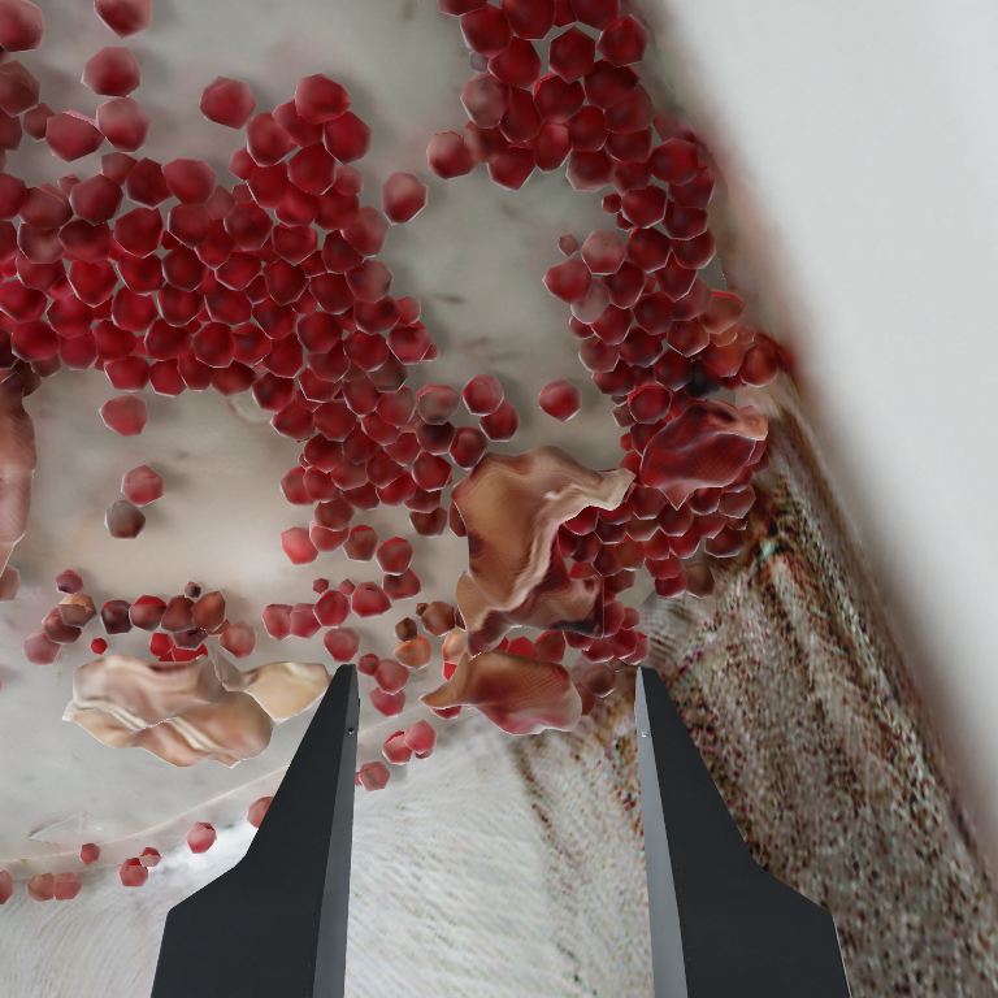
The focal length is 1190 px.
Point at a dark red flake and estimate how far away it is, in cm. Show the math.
Position in the image: (702, 445)
Edges: (668, 421), (737, 476)
Apparent size = √((737 - 668)² + (476 - 421)²) = 88 px
Physical size ≈ 1.1 cm
Depth = focal length · physical size / apparent size = 1190 · 1.1 / 88 = 14.9 cm
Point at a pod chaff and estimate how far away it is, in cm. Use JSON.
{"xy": [525, 547], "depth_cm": 14.3}
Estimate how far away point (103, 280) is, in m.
0.120
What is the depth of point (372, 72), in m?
0.111
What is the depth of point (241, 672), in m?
0.159
